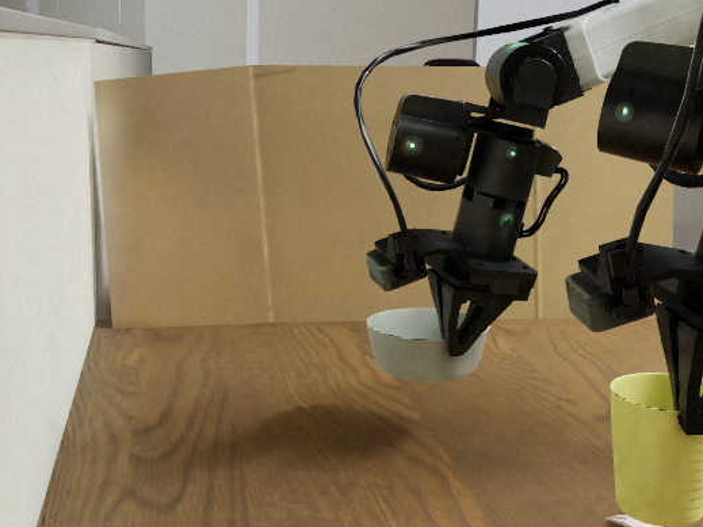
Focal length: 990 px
- What is the distance between the camera and pixel (274, 98)?
- 132.7 cm
- how far apart the yellow cup at (661, 459) and the light gray bowl at (412, 356)
- 32.3 cm
- For this image, is the light gray bowl at (412, 356) less than 200 cm away from the camera? True or false?
- true
- So which is further, the yellow cup at (661, 459) or pixel (427, 422)?
- pixel (427, 422)
- Tell me how far into the scene pixel (49, 508) sits, measured from the camera.
- 79.6 cm
- From the viewpoint of this shot, is pixel (245, 113) under 200 cm away? True or false?
- true
- From where this photo was taken, how far away is pixel (182, 172)?
- 130.4 cm
- What is the depth value of pixel (516, 226)?
- 85.2 cm
